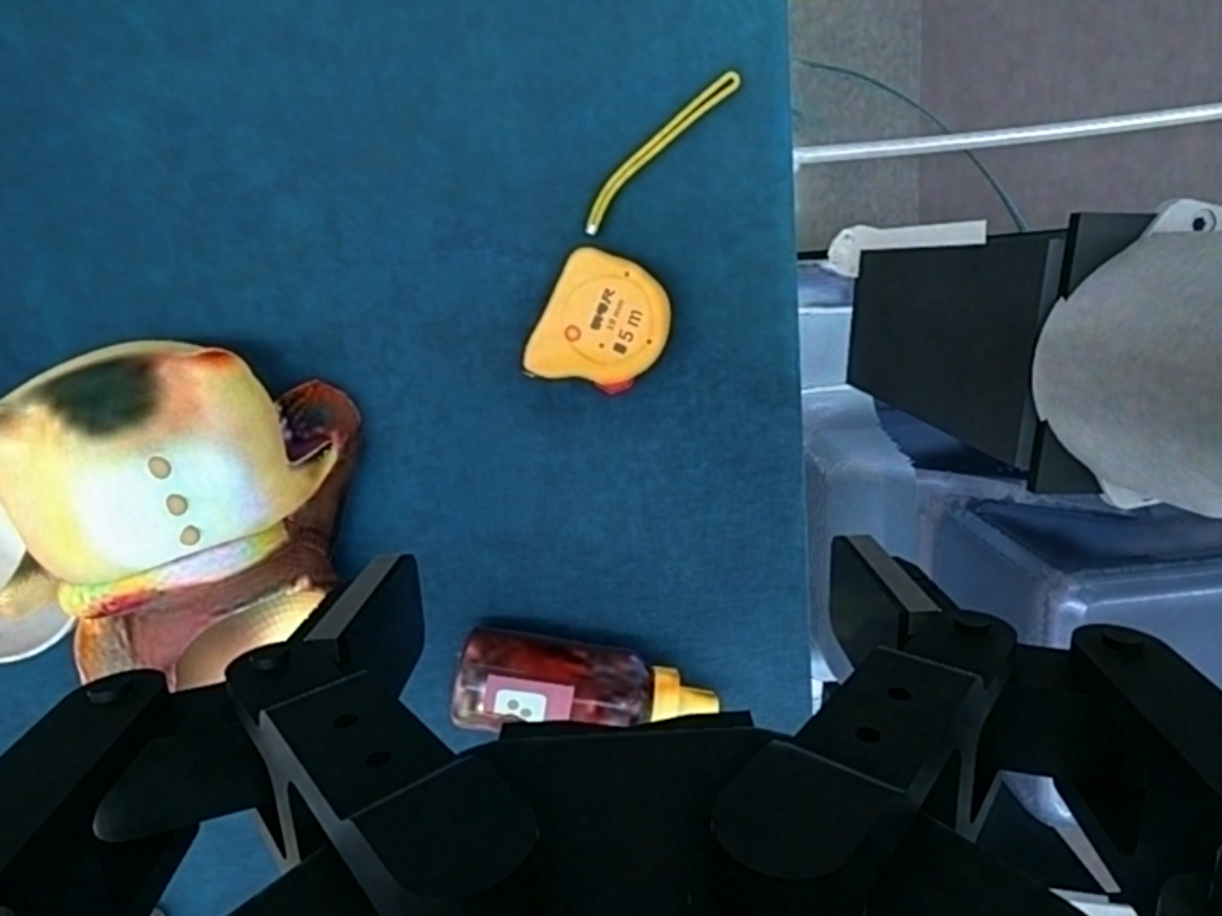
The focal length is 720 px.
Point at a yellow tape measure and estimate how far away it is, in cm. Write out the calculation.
Position in the image: (581, 320)
Endpoints: (580, 375), (634, 264)
Size in the image = sqrt((634 - 580)**2 + (375 - 264)**2) = 123 px
Real size ~ 6.7 cm
Depth = focal length * real size / size in the image = 720 * 6.7 / 123 = 39.2 cm
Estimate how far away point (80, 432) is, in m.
0.314
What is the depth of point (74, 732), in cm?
8.7
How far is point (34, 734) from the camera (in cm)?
8.7
